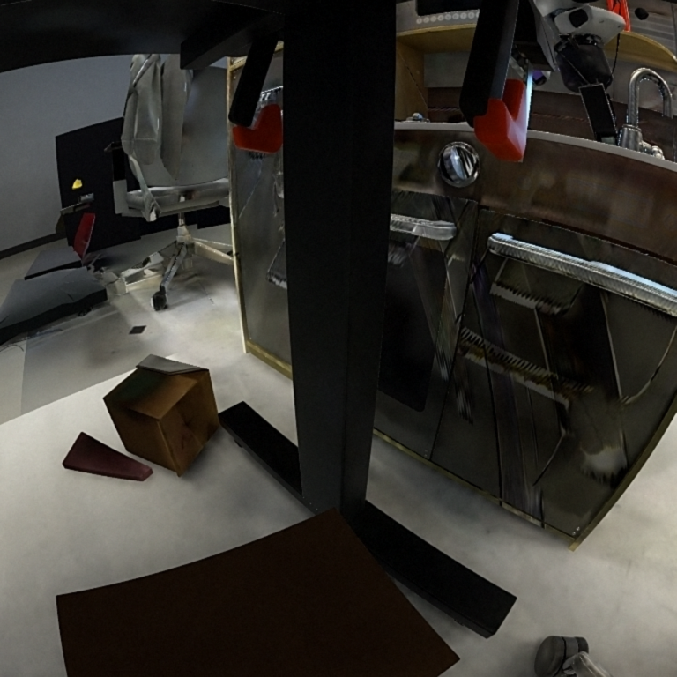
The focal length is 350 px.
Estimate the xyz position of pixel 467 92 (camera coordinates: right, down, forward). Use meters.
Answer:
(0.072, -0.137, 0.153)

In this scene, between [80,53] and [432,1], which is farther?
[432,1]

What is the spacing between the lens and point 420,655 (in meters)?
0.204

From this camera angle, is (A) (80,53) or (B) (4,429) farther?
(B) (4,429)

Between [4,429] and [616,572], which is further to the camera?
[4,429]

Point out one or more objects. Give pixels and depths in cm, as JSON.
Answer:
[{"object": "dishwasher door", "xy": [579, 427], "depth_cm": 37.4}, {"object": "carton", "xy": [156, 416], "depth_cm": 51.0}, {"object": "tap spout", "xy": [634, 78], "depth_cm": 30.2}, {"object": "oven knob", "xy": [457, 162], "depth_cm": 36.3}, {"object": "chair", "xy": [191, 110], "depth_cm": 103.0}]

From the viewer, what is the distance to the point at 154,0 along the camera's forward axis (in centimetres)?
18.3

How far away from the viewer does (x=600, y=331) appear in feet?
1.063

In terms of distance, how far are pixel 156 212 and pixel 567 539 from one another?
147.6 cm

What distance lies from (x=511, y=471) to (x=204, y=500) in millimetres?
504

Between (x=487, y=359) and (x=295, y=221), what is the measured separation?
0.317 metres

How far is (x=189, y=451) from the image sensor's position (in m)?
0.590

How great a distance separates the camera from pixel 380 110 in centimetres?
21.9

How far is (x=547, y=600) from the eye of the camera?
0.347 m

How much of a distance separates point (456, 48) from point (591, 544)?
101.4cm

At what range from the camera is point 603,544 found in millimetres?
407

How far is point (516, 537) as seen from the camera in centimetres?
45.7

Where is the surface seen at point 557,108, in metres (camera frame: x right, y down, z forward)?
(0.451, -0.473, 0.515)
